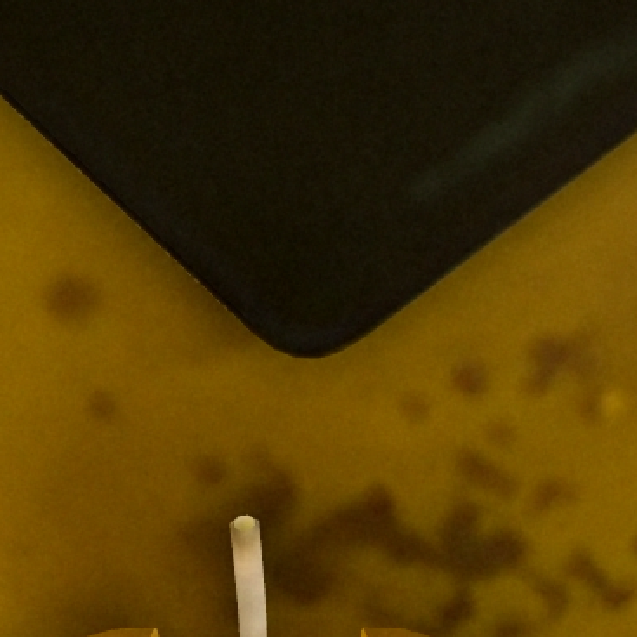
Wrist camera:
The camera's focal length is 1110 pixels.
which of the spot at pixel (x=603, y=68) and the short white tube seen at (x=247, y=540) does the camera see from farther away The short white tube seen at (x=247, y=540)
From where this photo was taken, how far away is the spot at pixel (x=209, y=271)? About 10.2 cm
depth from camera for the spot at pixel (x=309, y=4) About 9.1 cm
Please give distance of the spot at pixel (x=209, y=271) from the short white tube seen at (x=247, y=540). About 3.6 cm
How far is the spot at pixel (x=384, y=294) from where the picture was taken? About 10.4 cm
